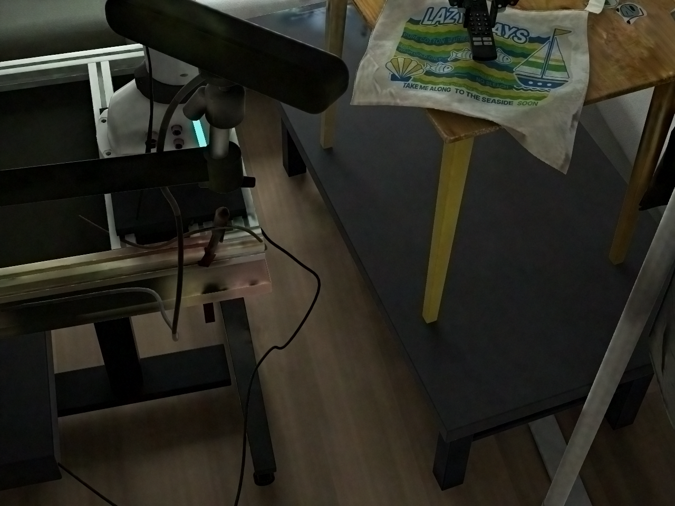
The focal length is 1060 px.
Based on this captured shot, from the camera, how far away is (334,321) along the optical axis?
2.507 m

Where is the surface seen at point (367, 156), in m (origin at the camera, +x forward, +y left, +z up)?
(2.257, -0.064, 0.205)

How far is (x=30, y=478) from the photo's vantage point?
2111 mm

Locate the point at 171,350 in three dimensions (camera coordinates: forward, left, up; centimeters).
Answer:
(245.2, 38.4, -22.6)

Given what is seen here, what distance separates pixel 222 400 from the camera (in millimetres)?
2365

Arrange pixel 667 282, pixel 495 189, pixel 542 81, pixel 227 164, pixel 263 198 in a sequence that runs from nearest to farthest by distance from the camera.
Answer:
pixel 227 164 < pixel 542 81 < pixel 667 282 < pixel 495 189 < pixel 263 198

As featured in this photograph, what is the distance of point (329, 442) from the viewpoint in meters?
2.298

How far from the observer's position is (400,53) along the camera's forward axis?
1650 mm

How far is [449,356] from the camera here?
1929 mm

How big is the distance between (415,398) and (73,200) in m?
0.965

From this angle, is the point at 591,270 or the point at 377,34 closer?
the point at 377,34

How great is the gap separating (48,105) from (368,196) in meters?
0.663

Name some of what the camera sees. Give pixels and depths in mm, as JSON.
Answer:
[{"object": "coat stand", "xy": [632, 322], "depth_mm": 1652}]

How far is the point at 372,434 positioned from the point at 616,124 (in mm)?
907

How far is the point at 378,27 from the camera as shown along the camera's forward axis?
1697 mm

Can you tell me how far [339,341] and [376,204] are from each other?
0.435 meters

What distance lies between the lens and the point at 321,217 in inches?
107.04

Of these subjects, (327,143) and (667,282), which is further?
(327,143)
